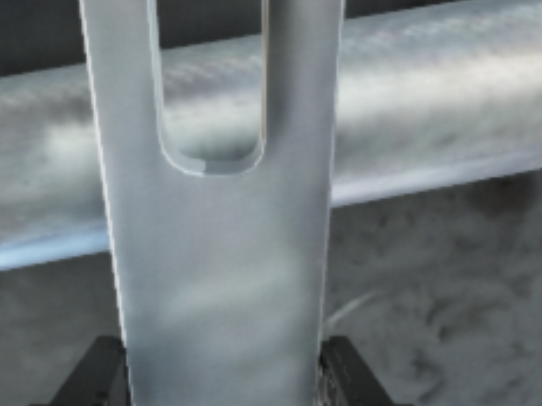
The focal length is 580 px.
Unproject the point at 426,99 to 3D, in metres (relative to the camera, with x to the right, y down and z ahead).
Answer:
(0.039, -0.027, 0.150)

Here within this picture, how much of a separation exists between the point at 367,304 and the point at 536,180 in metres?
0.084

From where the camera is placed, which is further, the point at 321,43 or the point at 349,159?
the point at 349,159

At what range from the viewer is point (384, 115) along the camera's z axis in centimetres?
14.9

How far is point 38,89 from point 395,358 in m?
0.204

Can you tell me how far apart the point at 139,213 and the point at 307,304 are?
38 millimetres

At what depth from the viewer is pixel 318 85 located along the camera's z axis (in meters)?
0.096

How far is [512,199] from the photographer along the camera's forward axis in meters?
0.244

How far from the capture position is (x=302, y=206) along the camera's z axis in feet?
0.349

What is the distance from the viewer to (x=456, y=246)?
0.250 metres

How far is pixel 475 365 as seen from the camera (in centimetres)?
29.1

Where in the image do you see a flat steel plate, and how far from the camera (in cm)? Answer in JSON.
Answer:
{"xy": [204, 236], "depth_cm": 10.8}

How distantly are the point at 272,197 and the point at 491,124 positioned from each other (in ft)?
0.259

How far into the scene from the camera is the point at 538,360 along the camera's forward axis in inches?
11.77

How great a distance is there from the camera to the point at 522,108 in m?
0.156

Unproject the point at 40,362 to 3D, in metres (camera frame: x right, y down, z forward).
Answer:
(-0.095, 0.065, 0.235)
